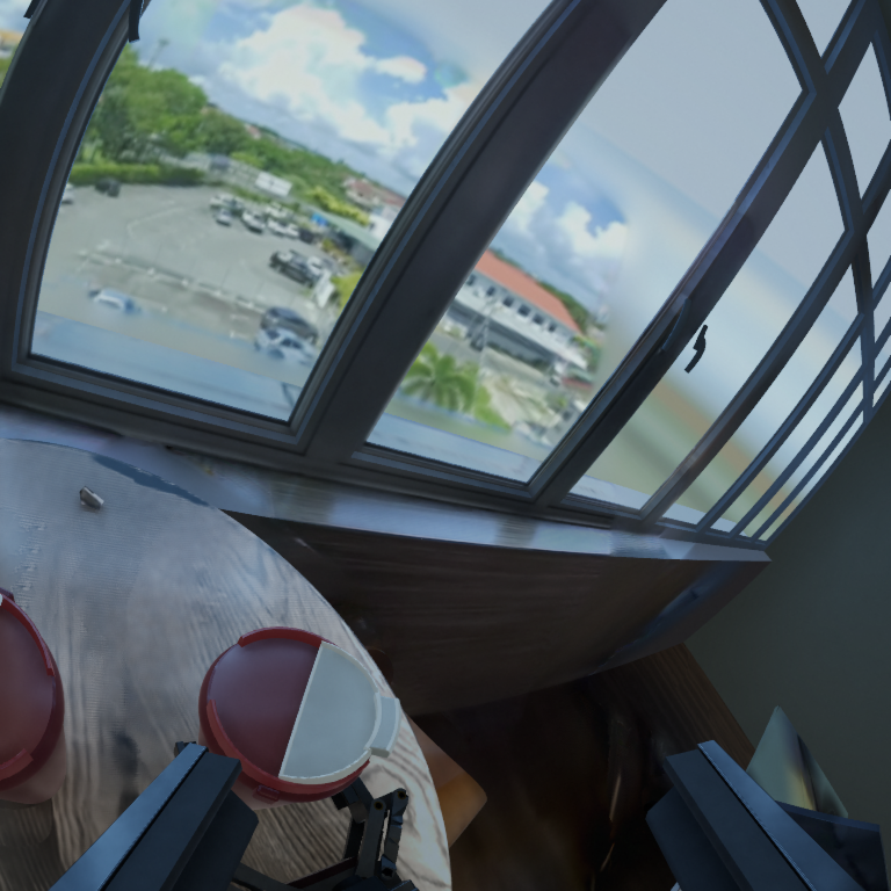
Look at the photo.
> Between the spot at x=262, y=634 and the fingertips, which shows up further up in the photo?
The spot at x=262, y=634.
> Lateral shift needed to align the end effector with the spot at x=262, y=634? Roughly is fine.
Left: 0.09 m.
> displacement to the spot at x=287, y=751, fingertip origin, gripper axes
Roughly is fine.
Left: 0.07 m, down: 0.06 m, forward: 0.07 m.
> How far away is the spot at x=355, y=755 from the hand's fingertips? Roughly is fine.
0.11 m.
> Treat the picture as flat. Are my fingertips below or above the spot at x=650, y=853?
Above.
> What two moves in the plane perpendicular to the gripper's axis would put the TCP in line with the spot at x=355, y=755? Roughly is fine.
Left: 0.04 m, down: 0.07 m.
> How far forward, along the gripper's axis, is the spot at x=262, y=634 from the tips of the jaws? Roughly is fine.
0.11 m.
